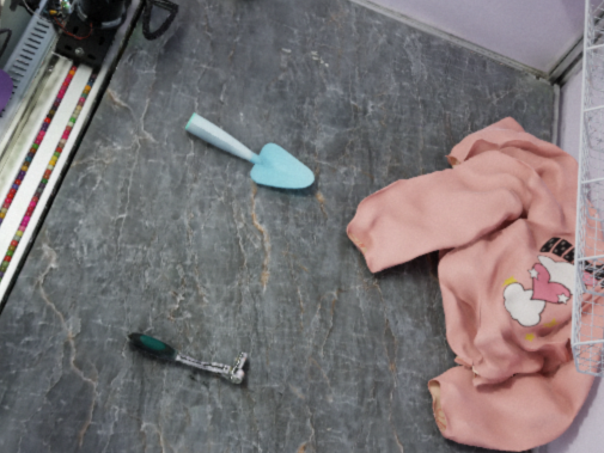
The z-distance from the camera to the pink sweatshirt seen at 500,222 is 4 feet.
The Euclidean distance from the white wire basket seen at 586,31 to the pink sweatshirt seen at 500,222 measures 1 foot.
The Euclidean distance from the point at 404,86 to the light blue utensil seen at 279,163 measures 1 foot.
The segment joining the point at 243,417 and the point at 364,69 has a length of 2 feet.
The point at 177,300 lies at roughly 4 feet from the camera.
